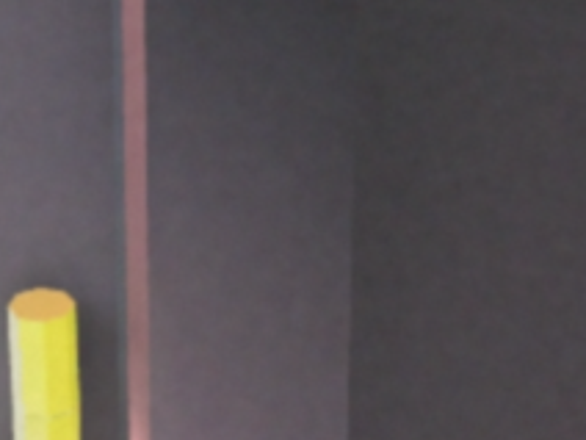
Give me the depth of the yellow cylinder located at <34, 341>. In m, please.
Approximately 1.19 m
Give me the depth of the spot at <53, 413>. In m, please.
Approximately 1.21 m
Give me the depth of the spot at <20, 374>. In m, please.
Approximately 1.20 m
